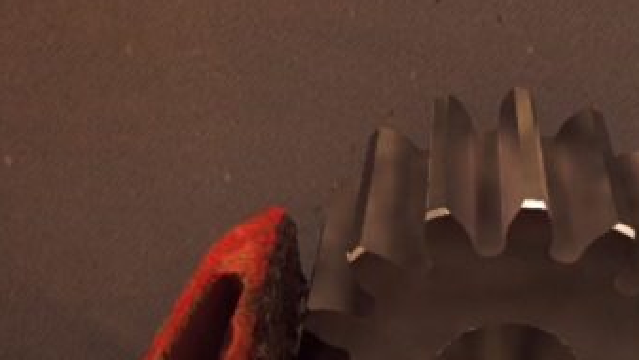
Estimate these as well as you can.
Prompt: The point at x=321, y=19 — depth (cm)? Answer in a sentence.
Response: From the viewpoint of this photo, the point at x=321, y=19 is 20.5 cm away.

Prompt: Estimate the distance that separates the point at x=571, y=97 and the point at x=103, y=290. (in cm) Answer in a sentence.
Response: The point at x=571, y=97 and the point at x=103, y=290 sit about 10.2 cm from each other.

Prompt: Camera-to-point at x=414, y=243 range (cm)? Answer in a sentence.
Response: Along the camera's viewing axis, the point at x=414, y=243 is 9.7 cm out.

Prompt: camera to the point at x=76, y=97 distance pls
(in cm) Answer in a sentence.
Response: The distance between the camera and the point at x=76, y=97 comes out to 21.2 cm.

Prompt: Let me know the depth of the point at x=173, y=317. (in cm) Answer in a sentence.
Response: Seen from the camera, the point at x=173, y=317 lies at a depth of 9.8 cm.

Prompt: In this image, is the point at x=29, y=307 over 30 cm away from the camera?
Response: Nope

